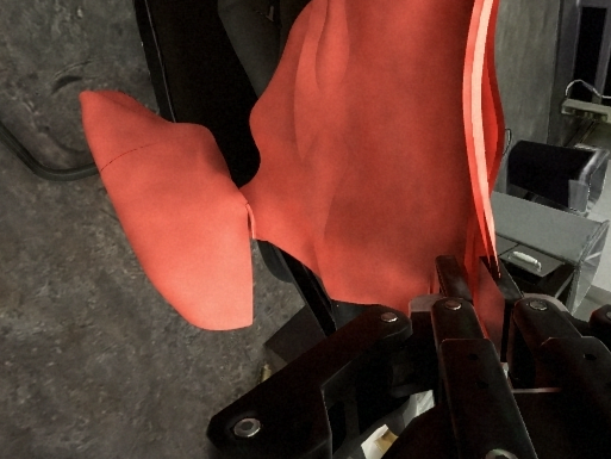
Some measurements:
Query: distance camera the pink cloth at 411,186
Answer in centimetres. Leave out the unit.
Result: 17.4
Query: Which is closer: the surface at 130,266, the surface at 525,346?
Result: surface at 525,346
Query: Is the surface at 22,285 more than 220 centimeters from where the picture was taken? Yes or no?
Result: No
Query: The surface at 130,266 from the pink cloth at 411,186, distance? Answer in centimetres. Leave out the unit.
Result: 117.8
Query: What's the as-the-crow-flies distance from the surface at 111,265 to the surface at 505,396? Answer in centimetres. Leave out the unit.
Result: 123.7
Query: Is it more than 300 centimeters from the camera to the surface at 73,423? Yes or no?
Result: No
